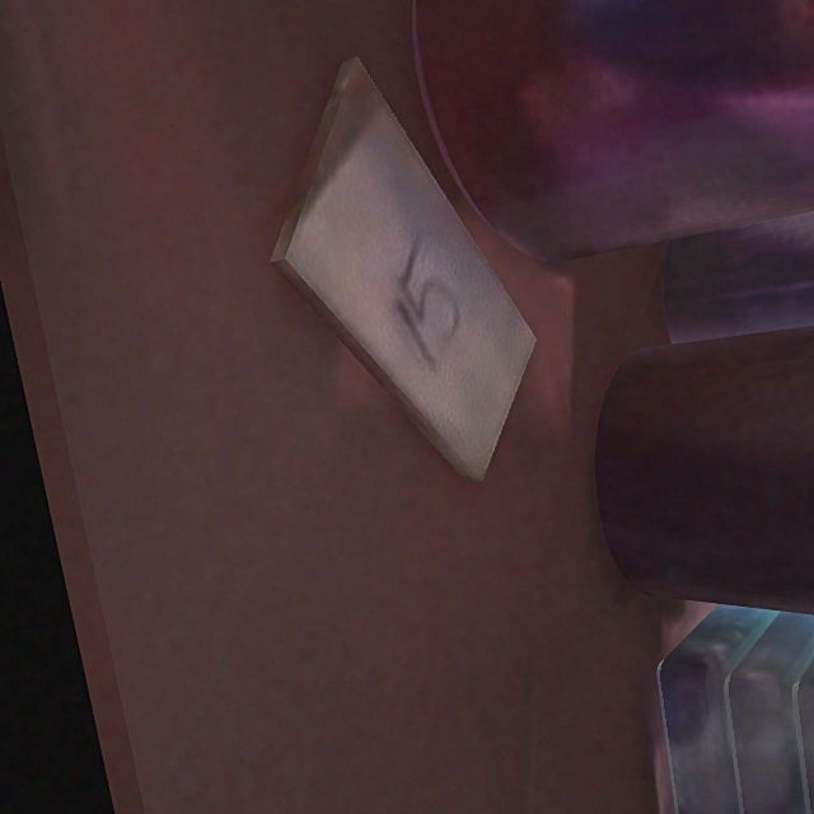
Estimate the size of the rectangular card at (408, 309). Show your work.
Real size ≈ 10.9 cm
Opposite edges: (309, 152), (495, 446)
Size in pixels = sqrt((495 - 309)^2 + (446 - 152)^2) = 348 px
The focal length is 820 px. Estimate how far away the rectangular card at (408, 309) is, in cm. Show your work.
Distance from the camera = focal length * real size / size in pixels = 820 * 10.9 / 348 = 25.7 cm
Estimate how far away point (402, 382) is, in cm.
23.6
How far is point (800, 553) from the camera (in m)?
0.28
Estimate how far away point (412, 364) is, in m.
0.24
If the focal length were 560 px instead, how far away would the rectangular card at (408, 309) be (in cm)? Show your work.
Distance from the camera = focal length * real size / size in pixels = 560 * 10.9 / 348 = 17.5 cm
